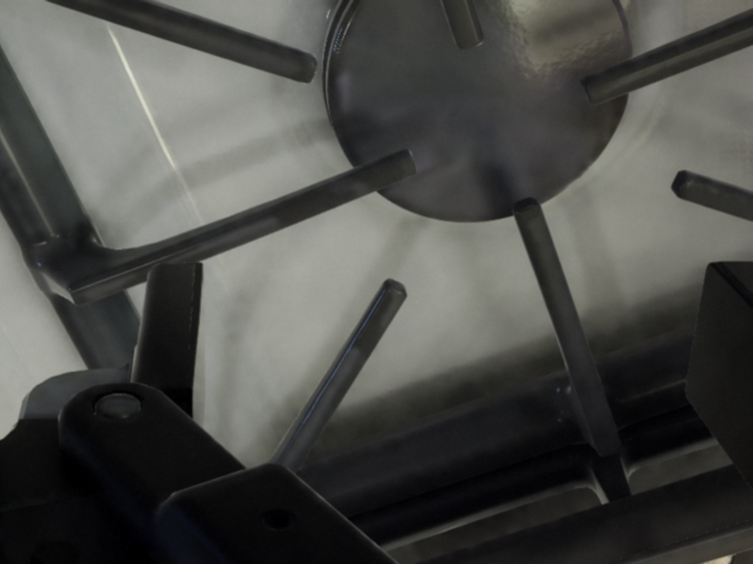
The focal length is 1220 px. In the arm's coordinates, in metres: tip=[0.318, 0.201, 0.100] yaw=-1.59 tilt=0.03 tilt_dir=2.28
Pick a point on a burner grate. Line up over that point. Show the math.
Burner grate: at (75, 282)
Where the gripper would land: (355, 27)
Offset right in the picture ≈ -0.073 m
Offset up in the picture ≈ -0.060 m
Picture right, in the arm's axes = (cos(yaw), sin(yaw)) = (cos(-1.59), sin(-1.59)) = (-0.019, -1.000)
Picture up, in the arm's axes = (-sin(yaw), cos(yaw)) = (1.000, -0.019)
Move = offset right * picture right + offset up * picture up = -0.073 * (-0.019, -1.000) + (-0.060) * (1.000, -0.019) = (-0.059, 0.074) m
Target = tip + move = (0.318, 0.201) + (-0.059, 0.074) = (0.259, 0.275) m
Distance to move = sqrt((-0.059)^2 + 0.074^2) = 0.095 m
Lined up already (within 0.02 m)? 0.095 >= 0.02, so no
